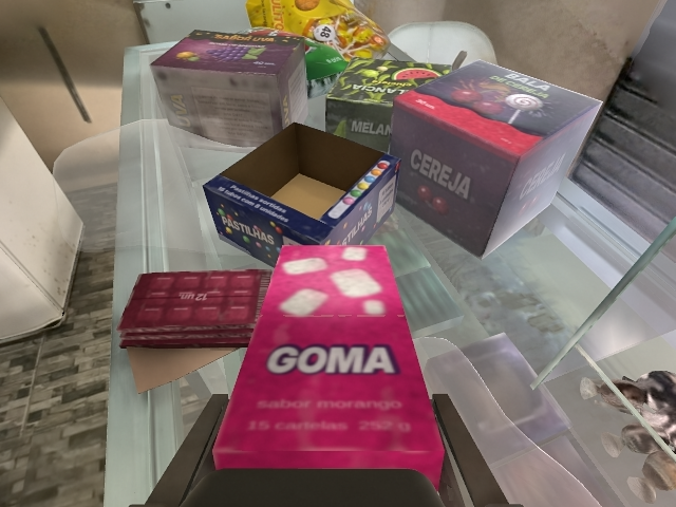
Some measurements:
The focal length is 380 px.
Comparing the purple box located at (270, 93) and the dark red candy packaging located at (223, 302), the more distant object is the purple box.
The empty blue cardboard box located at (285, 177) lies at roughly 398 mm from the camera.
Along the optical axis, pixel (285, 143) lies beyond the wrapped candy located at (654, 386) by 146 mm.
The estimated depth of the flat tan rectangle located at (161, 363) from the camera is 261 mm.
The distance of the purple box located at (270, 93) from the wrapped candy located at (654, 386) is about 387 mm.
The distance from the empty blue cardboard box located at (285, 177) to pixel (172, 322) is 197 mm.
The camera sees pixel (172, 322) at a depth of 259 mm.
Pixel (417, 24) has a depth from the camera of 1638 mm.
